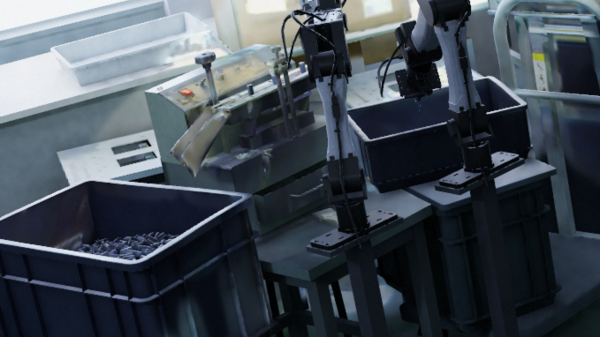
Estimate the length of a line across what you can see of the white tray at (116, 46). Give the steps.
Real size ≈ 41.9 cm
Opposite edges: (61, 68), (212, 28)
Apparent size = √((212 - 61)² + (68 - 28)²) = 156 px
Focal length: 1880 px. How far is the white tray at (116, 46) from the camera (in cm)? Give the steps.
Distance = focal length · real size / apparent size = 1880 · 41.9 / 156 = 504.9 cm
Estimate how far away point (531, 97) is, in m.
4.923
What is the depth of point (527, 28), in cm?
490.1
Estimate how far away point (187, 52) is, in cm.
507.2
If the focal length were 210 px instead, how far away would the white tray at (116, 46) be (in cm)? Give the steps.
Distance = focal length · real size / apparent size = 210 · 41.9 / 156 = 56.4 cm
